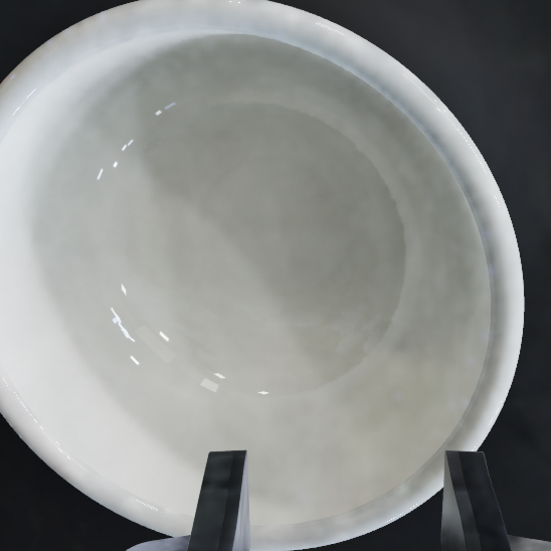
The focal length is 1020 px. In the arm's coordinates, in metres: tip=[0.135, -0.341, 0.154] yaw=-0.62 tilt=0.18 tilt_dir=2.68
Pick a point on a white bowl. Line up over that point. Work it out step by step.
White bowl: at (370, 295)
Going straight down, the gripper lands at: (394, 315)
Gap right in the picture: about -0.007 m
Gap up in the picture: about 0.003 m
Picture right, in the arm's axes = (cos(yaw), sin(yaw)) = (cos(-0.62), sin(-0.62)) = (0.814, -0.581)
Picture up, in the arm's axes = (-sin(yaw), cos(yaw)) = (0.581, 0.814)
Move = gap right * picture right + gap up * picture up = -0.007 * (0.814, -0.581) + 0.003 * (0.581, 0.814) = (-0.004, 0.007) m
Goal = tip + move = (0.135, -0.341) + (-0.004, 0.007) = (0.131, -0.334) m
Distance to move = sqrt((-0.004)^2 + 0.007^2) = 0.008 m
Already lined up (within 0.02 m)? 0.008 < 0.02, so yes
